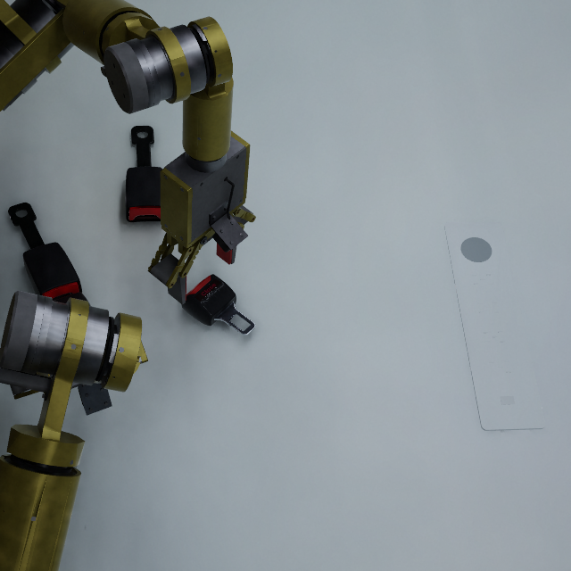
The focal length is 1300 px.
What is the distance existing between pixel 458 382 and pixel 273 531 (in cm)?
28.6

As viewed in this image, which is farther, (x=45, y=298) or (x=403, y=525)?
(x=403, y=525)

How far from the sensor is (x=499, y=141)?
172.3 cm

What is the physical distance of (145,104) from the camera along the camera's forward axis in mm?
1175

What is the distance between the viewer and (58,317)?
1021 millimetres

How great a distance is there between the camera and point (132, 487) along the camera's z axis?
1.390m

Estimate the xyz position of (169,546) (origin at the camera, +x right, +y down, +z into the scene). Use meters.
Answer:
(-0.121, 0.271, 1.354)

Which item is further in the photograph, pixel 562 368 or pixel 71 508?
pixel 562 368

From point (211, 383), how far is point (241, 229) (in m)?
0.193

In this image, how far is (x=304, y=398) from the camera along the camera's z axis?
1470mm

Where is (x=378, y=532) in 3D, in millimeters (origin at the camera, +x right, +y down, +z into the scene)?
(99, 261, 1380)

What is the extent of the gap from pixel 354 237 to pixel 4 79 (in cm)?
47.5

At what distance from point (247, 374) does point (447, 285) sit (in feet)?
0.904

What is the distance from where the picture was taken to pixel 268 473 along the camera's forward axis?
1412 millimetres

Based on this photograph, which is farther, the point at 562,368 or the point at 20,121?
the point at 20,121

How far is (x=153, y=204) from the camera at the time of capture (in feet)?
5.173

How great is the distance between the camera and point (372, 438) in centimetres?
144.6
